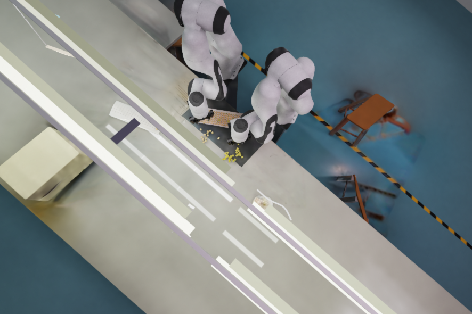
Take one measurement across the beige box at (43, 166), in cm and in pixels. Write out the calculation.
Actual size ≈ 26.3 cm
Edges: (25, 145), (62, 187)
Apparent size = sqrt((62 - 25)^2 + (187 - 145)^2) = 56 px
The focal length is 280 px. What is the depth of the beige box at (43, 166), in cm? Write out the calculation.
Distance = focal length * actual size / apparent size = 280 * 26.3 / 56 = 131.5 cm
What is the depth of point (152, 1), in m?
1.886
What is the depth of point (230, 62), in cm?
160.8
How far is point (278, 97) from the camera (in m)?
1.100
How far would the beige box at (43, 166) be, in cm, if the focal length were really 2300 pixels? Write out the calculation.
Distance = focal length * actual size / apparent size = 2300 * 26.3 / 56 = 1080.2 cm
